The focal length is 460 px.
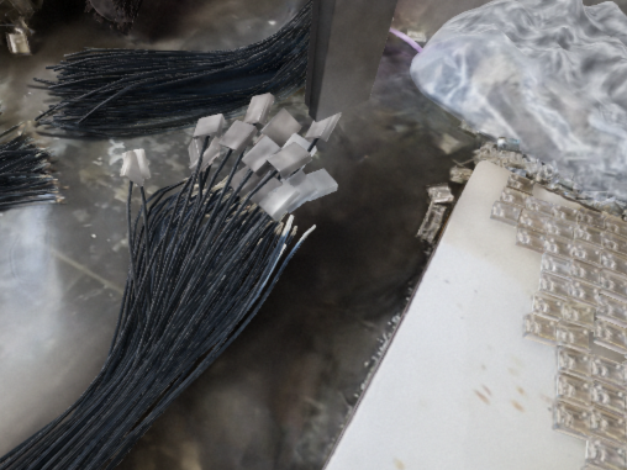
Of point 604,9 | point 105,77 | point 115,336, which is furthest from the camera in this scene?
point 604,9

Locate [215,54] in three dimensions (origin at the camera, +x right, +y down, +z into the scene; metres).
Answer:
(-0.072, -0.133, 0.338)

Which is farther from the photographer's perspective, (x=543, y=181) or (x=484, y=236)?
(x=543, y=181)

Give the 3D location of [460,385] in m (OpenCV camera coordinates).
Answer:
(0.071, 0.072, 0.216)

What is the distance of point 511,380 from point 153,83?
0.961ft

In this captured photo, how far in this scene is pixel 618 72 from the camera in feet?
1.122

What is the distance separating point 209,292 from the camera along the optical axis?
205 mm

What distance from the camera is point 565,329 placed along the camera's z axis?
232 mm

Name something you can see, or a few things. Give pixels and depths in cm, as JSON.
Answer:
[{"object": "connector", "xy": [577, 389], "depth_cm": 21.8}]

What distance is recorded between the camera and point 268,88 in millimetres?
345

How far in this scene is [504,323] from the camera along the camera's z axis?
0.772ft

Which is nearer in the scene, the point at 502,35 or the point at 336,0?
the point at 336,0

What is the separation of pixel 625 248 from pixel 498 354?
0.369ft

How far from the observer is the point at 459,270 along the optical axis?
0.821ft

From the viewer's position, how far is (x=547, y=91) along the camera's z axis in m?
0.340

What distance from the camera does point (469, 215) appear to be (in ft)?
0.892

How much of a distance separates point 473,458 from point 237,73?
11.27 inches

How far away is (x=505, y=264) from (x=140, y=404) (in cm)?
20.1
